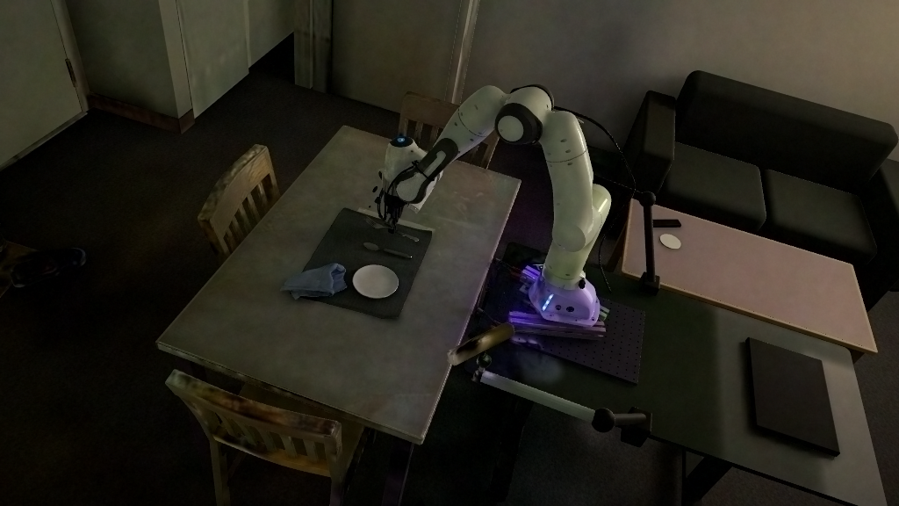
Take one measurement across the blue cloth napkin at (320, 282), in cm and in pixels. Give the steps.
Real size: about 16.3 cm
Edges: (290, 291), (343, 276)
Apparent size = sqrt((343 - 290)^2 + (291 - 276)^2) = 55 px
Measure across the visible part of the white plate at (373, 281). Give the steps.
Real size: about 14.0 cm
Edges: (352, 281), (398, 281)
Apparent size = 398 - 352 = 46 px
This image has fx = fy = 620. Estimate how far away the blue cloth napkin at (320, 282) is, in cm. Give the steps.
Depth = focal length * real size / apparent size = 620 * 16.3 / 55 = 183.7 cm
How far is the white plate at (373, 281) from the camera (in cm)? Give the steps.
Depth = focal length * real size / apparent size = 620 * 14.0 / 46 = 188.7 cm
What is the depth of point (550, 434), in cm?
251.3
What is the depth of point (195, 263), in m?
2.875
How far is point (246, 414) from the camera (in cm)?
139.7
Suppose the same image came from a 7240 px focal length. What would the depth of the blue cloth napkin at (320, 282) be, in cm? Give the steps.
Depth = focal length * real size / apparent size = 7240 * 16.3 / 55 = 2145.7 cm
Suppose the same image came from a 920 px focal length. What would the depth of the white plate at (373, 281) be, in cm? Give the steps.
Depth = focal length * real size / apparent size = 920 * 14.0 / 46 = 280.0 cm
